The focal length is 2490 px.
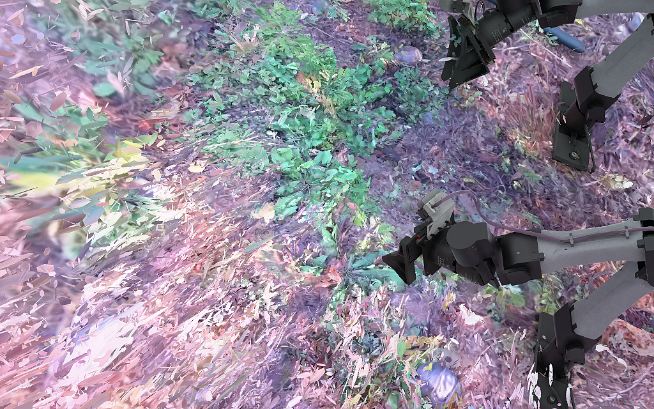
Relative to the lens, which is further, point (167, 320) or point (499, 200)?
point (499, 200)

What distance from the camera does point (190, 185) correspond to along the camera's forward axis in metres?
4.456

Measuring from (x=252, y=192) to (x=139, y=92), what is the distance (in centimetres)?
30.4

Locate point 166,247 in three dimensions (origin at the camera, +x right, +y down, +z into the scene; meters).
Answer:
(-0.281, 0.075, 4.356)

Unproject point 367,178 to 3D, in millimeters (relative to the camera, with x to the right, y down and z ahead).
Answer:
(76, -49, 4679)

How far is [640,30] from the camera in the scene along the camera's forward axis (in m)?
4.773

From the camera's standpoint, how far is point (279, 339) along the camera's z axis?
4.386m

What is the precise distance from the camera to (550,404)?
14.802ft

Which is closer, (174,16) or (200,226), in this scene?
(200,226)

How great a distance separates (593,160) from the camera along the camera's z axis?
493.6cm

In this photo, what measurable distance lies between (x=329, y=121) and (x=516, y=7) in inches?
16.19

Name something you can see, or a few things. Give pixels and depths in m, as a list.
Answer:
- leafy green weed (405, 98): 4.784 m
- pale dry leaf (619, 179): 4.968 m
- small weed (437, 87): 4.693 m

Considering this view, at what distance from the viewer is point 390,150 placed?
4.746m

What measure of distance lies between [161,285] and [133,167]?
209mm

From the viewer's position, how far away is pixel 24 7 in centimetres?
454.6

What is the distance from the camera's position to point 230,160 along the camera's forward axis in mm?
4512

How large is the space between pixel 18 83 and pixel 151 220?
33.3cm

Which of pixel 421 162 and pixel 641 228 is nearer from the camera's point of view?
pixel 641 228
